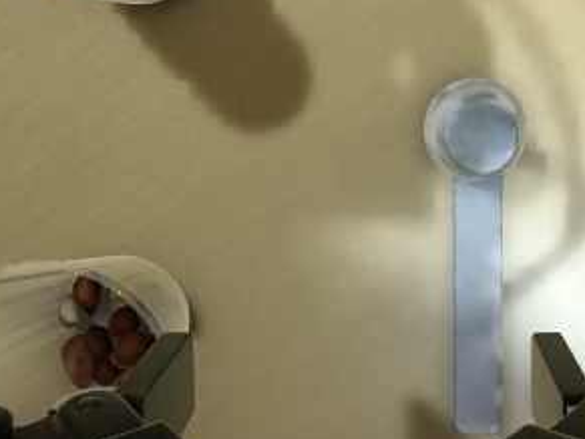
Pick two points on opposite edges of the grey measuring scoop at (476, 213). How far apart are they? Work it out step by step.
Physical size ~ 14.7 cm
Opposite edges: (476, 78), (476, 434)
Size in pixels = 434 - 78 = 356 px
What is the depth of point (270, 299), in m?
0.30
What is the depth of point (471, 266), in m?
0.29
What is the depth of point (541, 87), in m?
0.29
